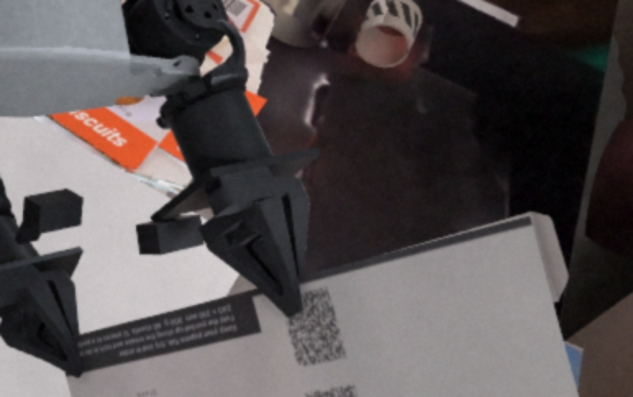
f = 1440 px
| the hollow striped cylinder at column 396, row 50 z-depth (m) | 2.31 |
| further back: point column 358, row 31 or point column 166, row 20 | point column 358, row 31 |
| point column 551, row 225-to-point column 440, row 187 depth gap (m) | 1.37 |
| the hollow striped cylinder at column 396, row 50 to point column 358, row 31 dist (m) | 0.07 |
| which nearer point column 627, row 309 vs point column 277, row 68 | point column 277, row 68 |
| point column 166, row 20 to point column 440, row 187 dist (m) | 1.25 |
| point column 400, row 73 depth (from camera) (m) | 2.31 |
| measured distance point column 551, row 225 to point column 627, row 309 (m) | 1.86 |
